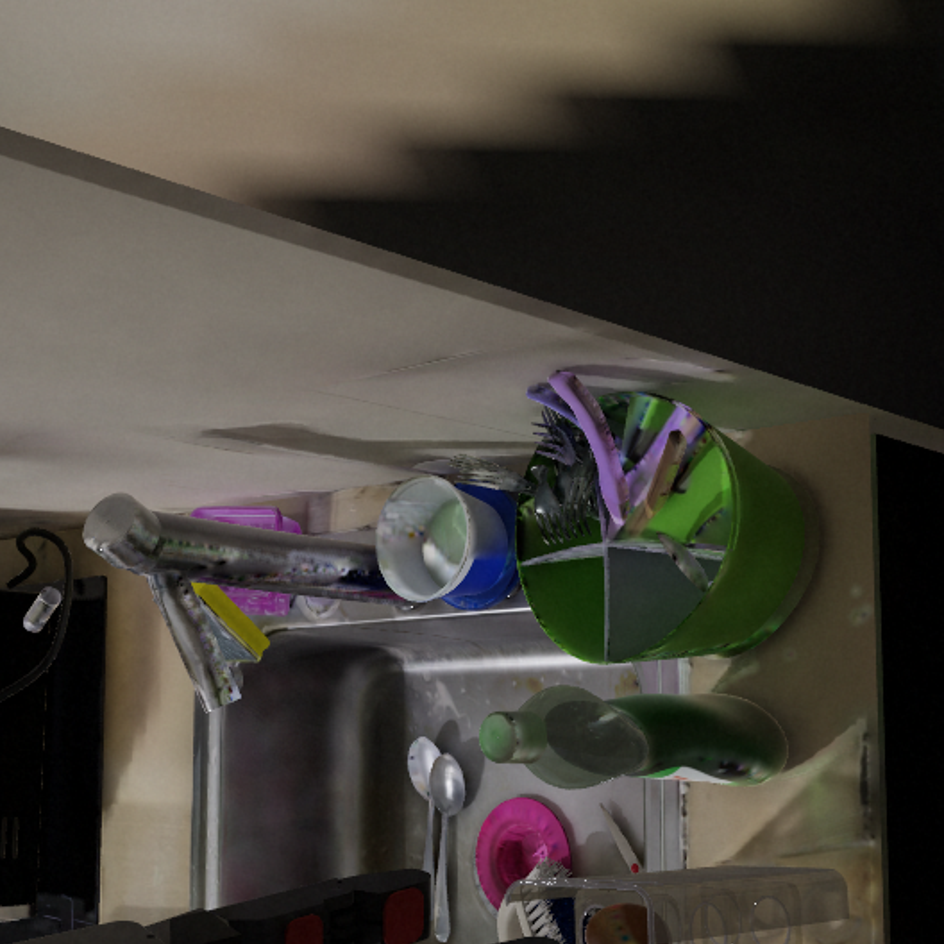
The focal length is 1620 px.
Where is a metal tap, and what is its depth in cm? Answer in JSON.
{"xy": [120, 531], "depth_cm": 112.3}
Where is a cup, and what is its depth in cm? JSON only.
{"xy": [429, 547], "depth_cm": 131.1}
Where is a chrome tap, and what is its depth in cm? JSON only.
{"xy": [299, 558], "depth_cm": 123.9}
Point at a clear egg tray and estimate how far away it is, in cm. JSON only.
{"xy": [716, 905], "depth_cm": 96.3}
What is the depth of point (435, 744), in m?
1.53
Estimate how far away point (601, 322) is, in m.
0.85
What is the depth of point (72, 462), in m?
1.29
